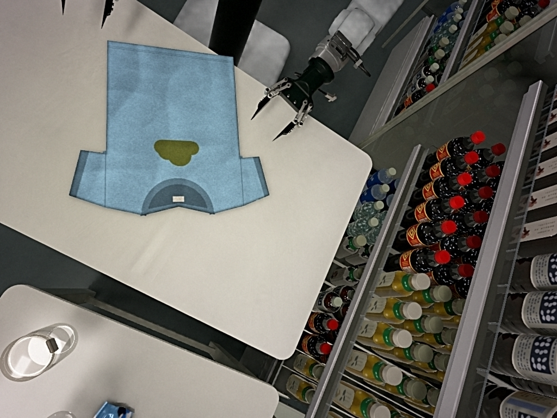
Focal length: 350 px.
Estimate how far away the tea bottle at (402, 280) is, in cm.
91.0
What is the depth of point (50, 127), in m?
0.73
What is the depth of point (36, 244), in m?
1.32
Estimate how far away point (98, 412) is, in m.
0.64
